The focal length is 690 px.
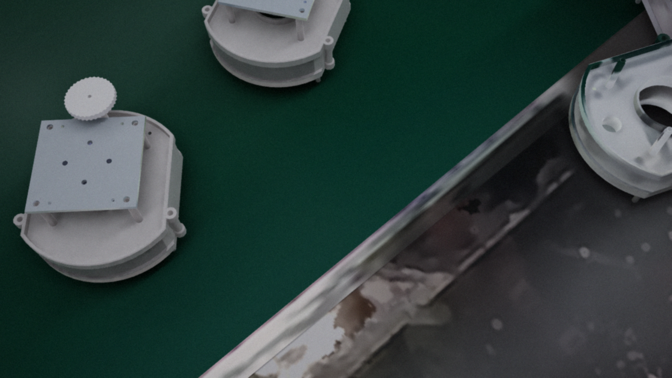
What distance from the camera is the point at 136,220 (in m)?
0.28

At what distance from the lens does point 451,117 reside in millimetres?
328

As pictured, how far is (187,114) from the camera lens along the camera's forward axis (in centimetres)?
33.2

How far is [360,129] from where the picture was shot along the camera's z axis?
326mm

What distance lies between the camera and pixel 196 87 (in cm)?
33.9

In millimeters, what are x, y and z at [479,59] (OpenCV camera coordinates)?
(71, -65, 344)

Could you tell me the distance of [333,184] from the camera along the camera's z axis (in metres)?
0.31

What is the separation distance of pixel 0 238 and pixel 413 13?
8.85 inches

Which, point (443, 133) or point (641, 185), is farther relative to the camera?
point (443, 133)

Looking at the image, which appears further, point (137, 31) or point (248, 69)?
point (137, 31)

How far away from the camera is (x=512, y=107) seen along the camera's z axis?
1.082 feet

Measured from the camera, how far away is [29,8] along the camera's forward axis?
1.199 feet

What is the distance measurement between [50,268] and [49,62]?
0.11 m

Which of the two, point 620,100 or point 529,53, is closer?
point 620,100

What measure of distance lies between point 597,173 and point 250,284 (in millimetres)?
152

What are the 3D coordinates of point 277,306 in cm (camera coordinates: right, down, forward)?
(-2.4, 4.9, 28.6)

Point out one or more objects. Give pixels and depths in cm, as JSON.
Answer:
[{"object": "white plastic gear wheel", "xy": [83, 104], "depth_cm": 27.4}, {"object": "light grey mechanical assembly", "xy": [83, 149], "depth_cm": 27.3}]

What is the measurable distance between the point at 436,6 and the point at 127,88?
16.3cm
